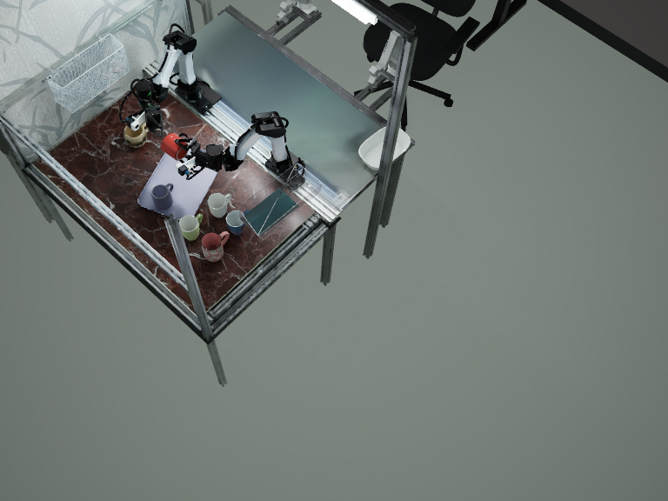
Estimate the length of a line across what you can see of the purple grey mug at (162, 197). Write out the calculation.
Actual size ≈ 11.5 cm
Edge pixels: (162, 184), (162, 210)
Size in pixels = 210 − 184 = 26 px
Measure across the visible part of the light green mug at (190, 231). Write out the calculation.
Actual size ≈ 11.2 cm
Edge pixels: (190, 215), (190, 240)
Size in pixels = 240 − 215 = 25 px
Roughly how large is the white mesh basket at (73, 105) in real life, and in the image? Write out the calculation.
Actual size ≈ 38.3 cm
Edge pixels: (54, 99), (124, 47)
Size in pixels = √((124 − 54)² + (99 − 47)²) = 87 px
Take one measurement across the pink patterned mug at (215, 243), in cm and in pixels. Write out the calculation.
Actual size ≈ 13.0 cm
Edge pixels: (215, 232), (215, 261)
Size in pixels = 261 − 232 = 29 px
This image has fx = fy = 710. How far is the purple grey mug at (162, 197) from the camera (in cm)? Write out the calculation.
Depth = focal length × actual size ÷ size in pixels = 710 × 11.5 ÷ 26 = 314.0 cm
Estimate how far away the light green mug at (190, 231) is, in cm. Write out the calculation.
Depth = focal length × actual size ÷ size in pixels = 710 × 11.2 ÷ 25 = 318.1 cm
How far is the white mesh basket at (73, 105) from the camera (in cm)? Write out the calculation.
Depth = focal length × actual size ÷ size in pixels = 710 × 38.3 ÷ 87 = 312.6 cm
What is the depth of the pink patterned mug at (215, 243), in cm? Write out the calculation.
Depth = focal length × actual size ÷ size in pixels = 710 × 13.0 ÷ 29 = 318.3 cm
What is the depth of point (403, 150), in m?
3.327
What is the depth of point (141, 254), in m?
3.065
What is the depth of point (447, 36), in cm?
410.0
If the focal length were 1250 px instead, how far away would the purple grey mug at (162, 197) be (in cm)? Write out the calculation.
Depth = focal length × actual size ÷ size in pixels = 1250 × 11.5 ÷ 26 = 552.9 cm
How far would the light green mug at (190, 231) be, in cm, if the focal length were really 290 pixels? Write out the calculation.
Depth = focal length × actual size ÷ size in pixels = 290 × 11.2 ÷ 25 = 129.9 cm
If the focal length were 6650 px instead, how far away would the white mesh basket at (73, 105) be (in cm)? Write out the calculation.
Depth = focal length × actual size ÷ size in pixels = 6650 × 38.3 ÷ 87 = 2927.5 cm
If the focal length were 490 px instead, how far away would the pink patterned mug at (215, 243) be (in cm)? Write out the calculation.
Depth = focal length × actual size ÷ size in pixels = 490 × 13.0 ÷ 29 = 219.7 cm
